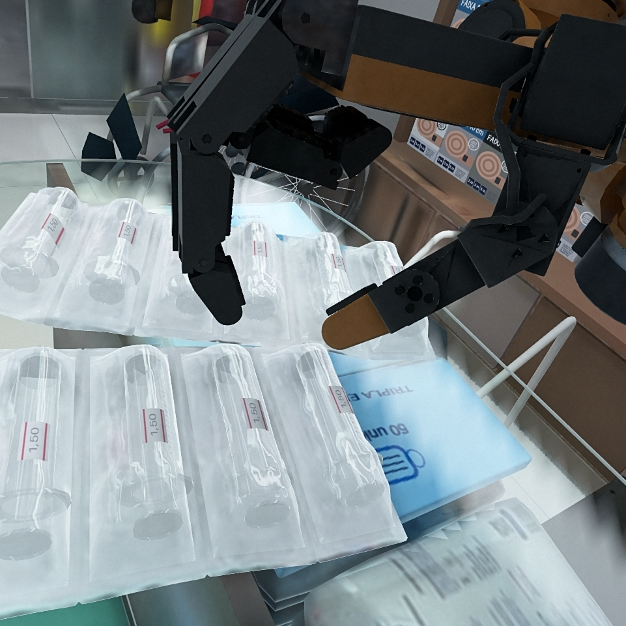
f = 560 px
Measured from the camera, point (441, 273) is 8.7 inches away.
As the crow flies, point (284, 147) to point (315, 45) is 3.0 inches.
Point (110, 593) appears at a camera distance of 9.1 inches.
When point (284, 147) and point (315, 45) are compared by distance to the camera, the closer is point (315, 45).
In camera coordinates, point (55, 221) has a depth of 14.9 inches.
